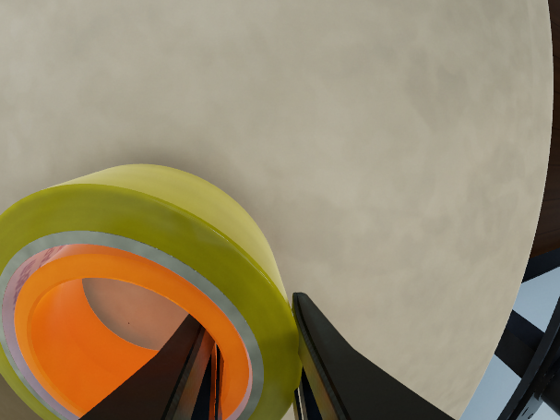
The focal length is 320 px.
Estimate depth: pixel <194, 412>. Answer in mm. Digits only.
73
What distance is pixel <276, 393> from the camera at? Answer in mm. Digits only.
79
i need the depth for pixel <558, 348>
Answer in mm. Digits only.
203
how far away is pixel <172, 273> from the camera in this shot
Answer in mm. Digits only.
69
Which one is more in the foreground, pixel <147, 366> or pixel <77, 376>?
pixel <147, 366>
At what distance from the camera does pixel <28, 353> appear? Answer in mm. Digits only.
66
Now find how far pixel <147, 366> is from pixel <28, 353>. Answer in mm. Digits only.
51
